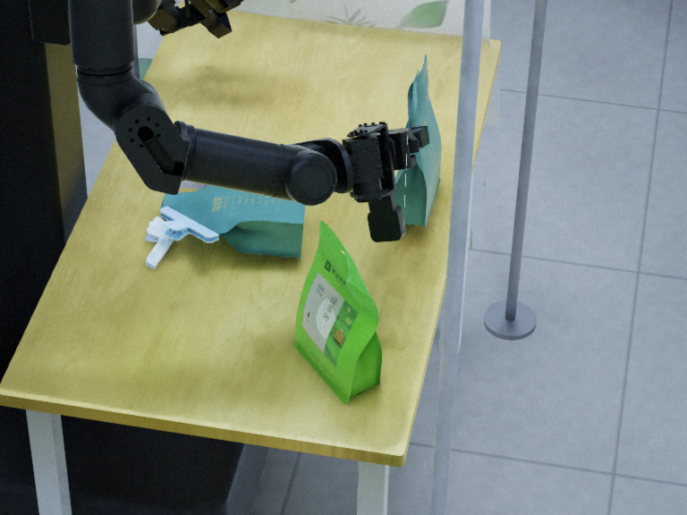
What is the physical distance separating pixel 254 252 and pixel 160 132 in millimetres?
469

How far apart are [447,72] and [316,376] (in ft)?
2.641

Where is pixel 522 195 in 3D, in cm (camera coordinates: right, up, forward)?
(35.2, 12.2, 380.2)

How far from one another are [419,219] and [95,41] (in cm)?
72.0

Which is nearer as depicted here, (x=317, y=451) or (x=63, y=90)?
(x=317, y=451)

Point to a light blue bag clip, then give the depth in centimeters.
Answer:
(178,231), 304.4 centimeters

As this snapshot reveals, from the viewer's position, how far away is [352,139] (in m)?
2.749

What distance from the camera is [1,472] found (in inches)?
128.11

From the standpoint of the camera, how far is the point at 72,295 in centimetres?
297.8

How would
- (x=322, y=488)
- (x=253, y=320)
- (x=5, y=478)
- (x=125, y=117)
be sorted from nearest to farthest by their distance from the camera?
1. (x=125, y=117)
2. (x=253, y=320)
3. (x=5, y=478)
4. (x=322, y=488)

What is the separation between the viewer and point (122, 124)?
2.579 m

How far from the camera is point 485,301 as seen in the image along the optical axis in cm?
408.6

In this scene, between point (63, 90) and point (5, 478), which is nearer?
point (63, 90)

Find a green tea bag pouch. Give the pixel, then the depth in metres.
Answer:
(327, 321), 2.801 metres

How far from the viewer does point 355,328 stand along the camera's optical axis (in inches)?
108.64

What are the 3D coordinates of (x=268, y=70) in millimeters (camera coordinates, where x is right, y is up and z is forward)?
(-132, 332, 3436)

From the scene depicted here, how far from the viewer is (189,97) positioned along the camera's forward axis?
3371mm

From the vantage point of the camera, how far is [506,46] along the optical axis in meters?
4.801

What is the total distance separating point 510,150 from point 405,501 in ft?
3.667
